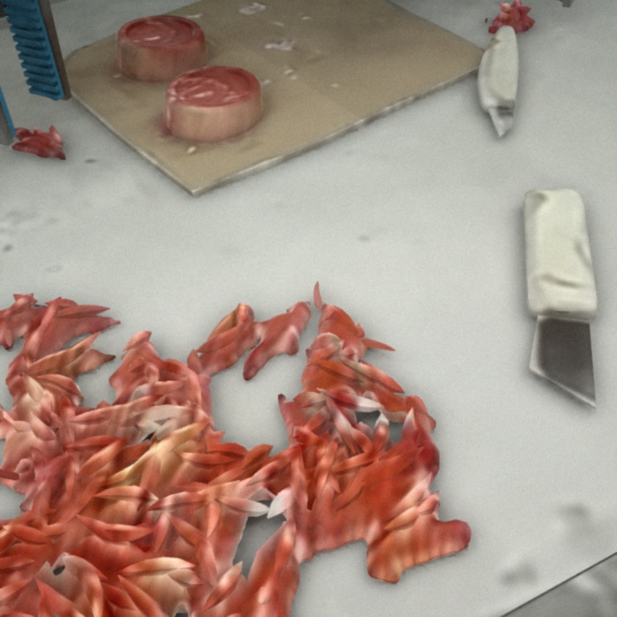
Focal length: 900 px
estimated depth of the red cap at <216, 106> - 36.6cm.
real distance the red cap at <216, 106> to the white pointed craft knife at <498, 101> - 11.8cm.
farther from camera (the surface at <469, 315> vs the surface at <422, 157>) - The surface at <422, 157>.
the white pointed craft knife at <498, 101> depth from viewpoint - 37.7cm.
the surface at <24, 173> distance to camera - 37.2cm.
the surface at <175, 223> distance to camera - 34.0cm.
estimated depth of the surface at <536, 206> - 32.1cm.
